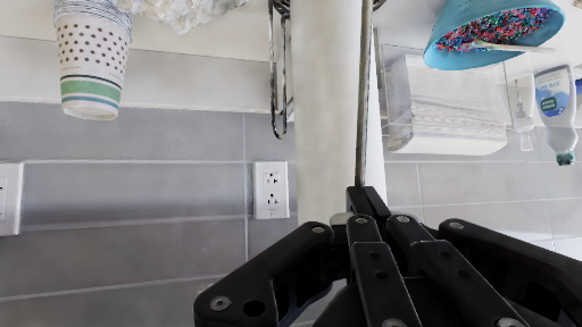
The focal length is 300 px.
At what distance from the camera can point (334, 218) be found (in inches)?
5.30

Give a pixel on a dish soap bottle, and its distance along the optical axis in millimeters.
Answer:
(553, 90), 690 millimeters

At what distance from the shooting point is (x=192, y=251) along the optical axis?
1.761 feet

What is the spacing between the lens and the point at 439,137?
57.9cm

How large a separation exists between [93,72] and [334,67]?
0.291 m

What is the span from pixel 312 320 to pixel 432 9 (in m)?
0.581

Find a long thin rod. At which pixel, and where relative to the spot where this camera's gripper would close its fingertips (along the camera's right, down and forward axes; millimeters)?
(360, 124), offset (-3, -42, -17)

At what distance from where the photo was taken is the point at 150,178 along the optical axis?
0.534 m

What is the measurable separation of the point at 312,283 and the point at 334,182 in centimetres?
18.1

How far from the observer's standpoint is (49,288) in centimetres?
47.0

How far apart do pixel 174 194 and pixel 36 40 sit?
1.107ft

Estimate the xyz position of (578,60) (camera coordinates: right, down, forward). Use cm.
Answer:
(63.8, -22.9, 66.9)

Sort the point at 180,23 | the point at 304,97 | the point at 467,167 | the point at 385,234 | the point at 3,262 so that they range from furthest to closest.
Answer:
the point at 467,167 > the point at 3,262 > the point at 180,23 > the point at 304,97 > the point at 385,234

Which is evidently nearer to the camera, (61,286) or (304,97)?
(304,97)

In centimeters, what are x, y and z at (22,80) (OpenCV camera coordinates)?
(-43.2, -13.4, 48.4)

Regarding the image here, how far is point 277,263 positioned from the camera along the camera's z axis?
0.096 meters

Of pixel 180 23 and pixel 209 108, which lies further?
pixel 209 108

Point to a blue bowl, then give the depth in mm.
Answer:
[451, 57], 527 mm

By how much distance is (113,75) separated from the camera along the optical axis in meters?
0.385

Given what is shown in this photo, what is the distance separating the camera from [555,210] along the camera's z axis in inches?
31.93
